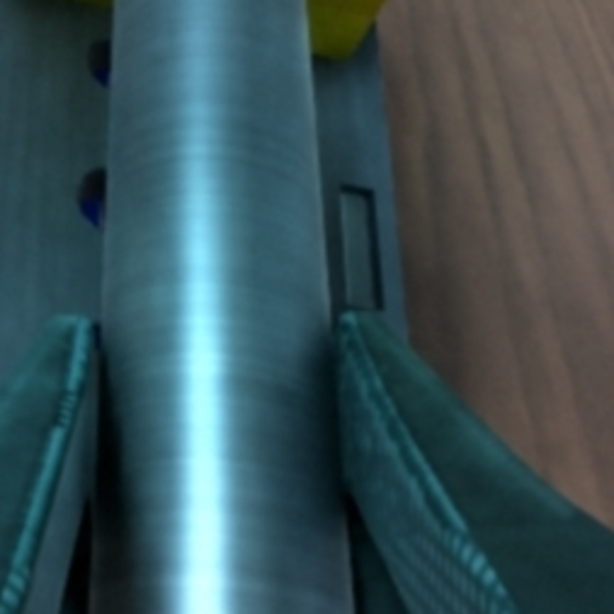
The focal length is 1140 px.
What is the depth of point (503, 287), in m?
0.283
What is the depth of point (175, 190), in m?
0.096
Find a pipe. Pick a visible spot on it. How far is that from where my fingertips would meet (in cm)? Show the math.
Where the fingertips would meet: pixel (211, 381), depth ≈ 10.1 cm
Pipe: pixel (226, 459), depth ≈ 8.3 cm
Forward = object depth − fingertip depth = 8.3 − 10.1 = -1.8 cm
Right of the fingertips ≈ 0.0 cm
Down from the fingertips ≈ 0.4 cm
Total distance = √(forward² + right² + down²) = √((-1.8)² + 0.0² + 0.4²) = 1.8 cm
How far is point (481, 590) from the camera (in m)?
0.057
